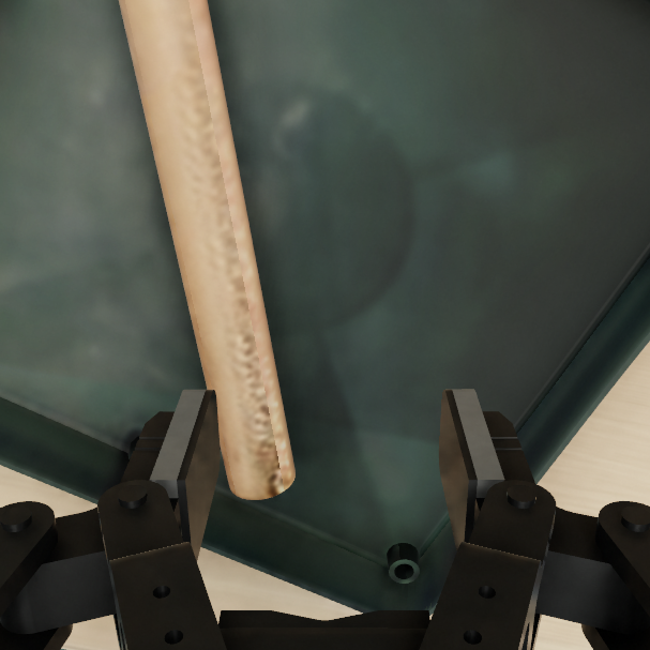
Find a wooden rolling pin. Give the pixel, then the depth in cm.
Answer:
(228, 333), 31.1 cm

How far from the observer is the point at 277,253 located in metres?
0.327

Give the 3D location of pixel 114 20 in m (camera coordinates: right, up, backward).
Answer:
(-0.073, 0.106, -0.292)

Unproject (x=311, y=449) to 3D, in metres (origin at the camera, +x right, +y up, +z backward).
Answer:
(-0.006, -0.054, -0.365)

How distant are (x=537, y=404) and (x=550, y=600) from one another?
21.3 cm

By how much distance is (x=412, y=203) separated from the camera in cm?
31.8

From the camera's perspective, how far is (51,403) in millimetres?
357

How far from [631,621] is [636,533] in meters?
0.017

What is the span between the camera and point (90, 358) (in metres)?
0.348

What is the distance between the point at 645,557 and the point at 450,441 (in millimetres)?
52

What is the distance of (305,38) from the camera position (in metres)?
0.293

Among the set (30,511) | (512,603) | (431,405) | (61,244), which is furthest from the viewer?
(431,405)

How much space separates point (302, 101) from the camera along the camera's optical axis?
302 mm

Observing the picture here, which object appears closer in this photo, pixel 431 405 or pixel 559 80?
pixel 559 80

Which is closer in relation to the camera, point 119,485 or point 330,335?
point 119,485

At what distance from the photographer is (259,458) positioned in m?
0.335

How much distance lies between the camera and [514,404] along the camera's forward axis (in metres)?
0.354

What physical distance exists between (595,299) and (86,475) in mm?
219
